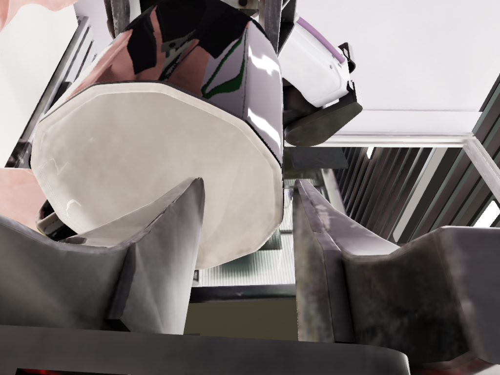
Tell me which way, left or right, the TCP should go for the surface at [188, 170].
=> left
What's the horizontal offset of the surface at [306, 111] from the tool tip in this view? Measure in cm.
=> Close to 6.3 centimeters to the right.
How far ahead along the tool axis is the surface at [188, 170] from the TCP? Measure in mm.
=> Still 33 millimeters.
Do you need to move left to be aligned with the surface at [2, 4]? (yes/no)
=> Yes.
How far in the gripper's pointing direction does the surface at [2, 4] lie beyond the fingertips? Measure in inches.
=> Roughly 11.4 inches ahead of the tips.
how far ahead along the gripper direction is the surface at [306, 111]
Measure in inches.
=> The surface at [306, 111] is 12.2 inches ahead.
